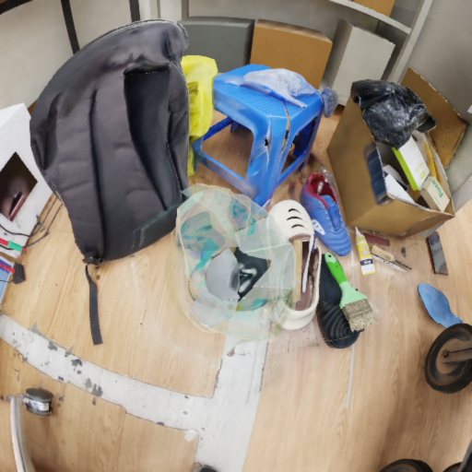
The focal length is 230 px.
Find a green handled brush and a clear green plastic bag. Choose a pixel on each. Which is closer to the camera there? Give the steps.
Green handled brush: pixel (353, 301), depth: about 40.1 cm
Clear green plastic bag: pixel (205, 239), depth: about 44.2 cm
Comparison: 40.1 < 44.2
Closer to the camera: green handled brush
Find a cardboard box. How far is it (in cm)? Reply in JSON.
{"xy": [396, 218], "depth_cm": 47.9}
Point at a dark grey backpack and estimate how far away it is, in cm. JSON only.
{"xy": [110, 123], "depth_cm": 30.0}
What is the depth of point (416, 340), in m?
0.441
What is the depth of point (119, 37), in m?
0.213
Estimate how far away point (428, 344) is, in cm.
43.4
